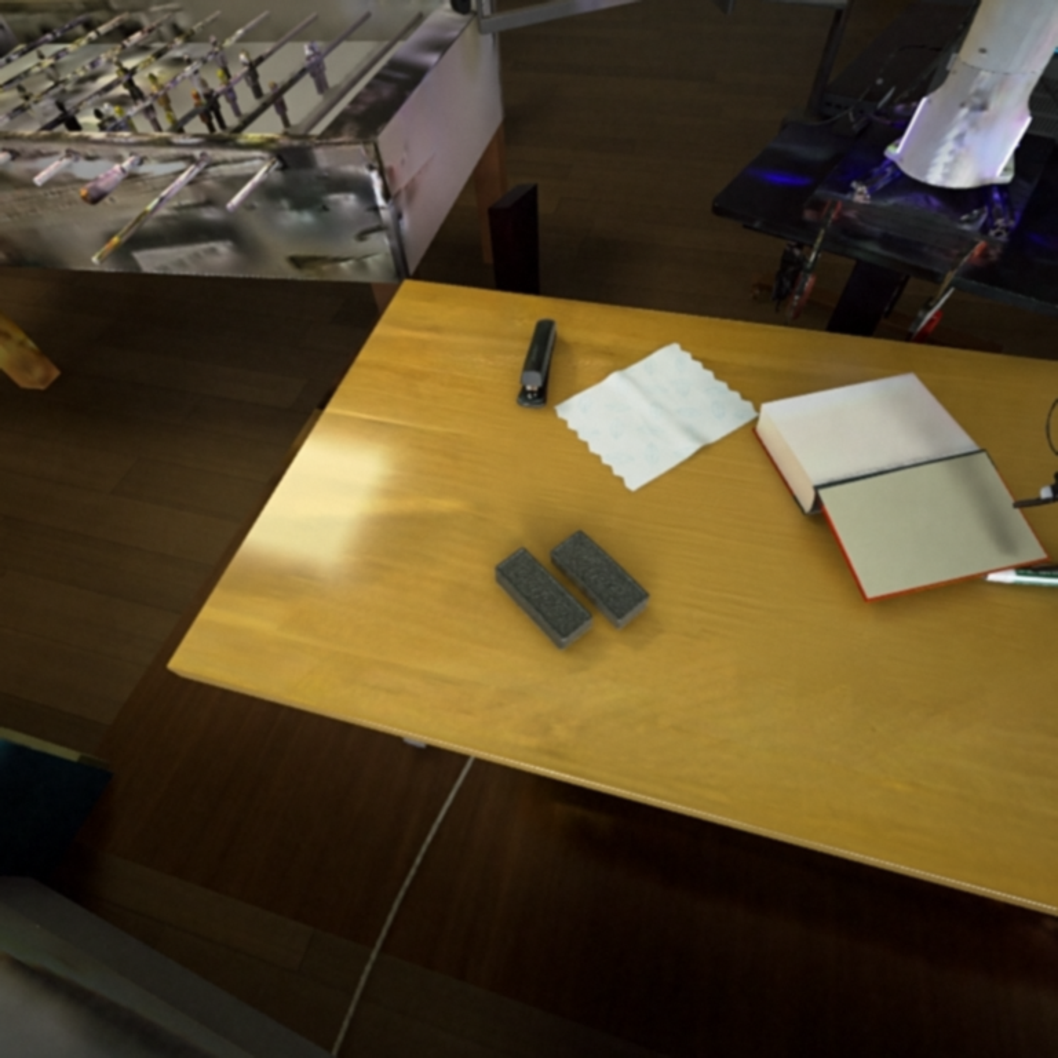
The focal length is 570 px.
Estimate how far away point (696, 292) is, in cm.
220.4
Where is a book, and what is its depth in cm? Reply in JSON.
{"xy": [941, 525], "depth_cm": 68.7}
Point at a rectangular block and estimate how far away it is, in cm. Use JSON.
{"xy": [557, 608], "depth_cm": 65.5}
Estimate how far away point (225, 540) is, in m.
1.671
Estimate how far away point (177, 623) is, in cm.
153.1
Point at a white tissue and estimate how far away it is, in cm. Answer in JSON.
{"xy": [682, 402], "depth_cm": 85.6}
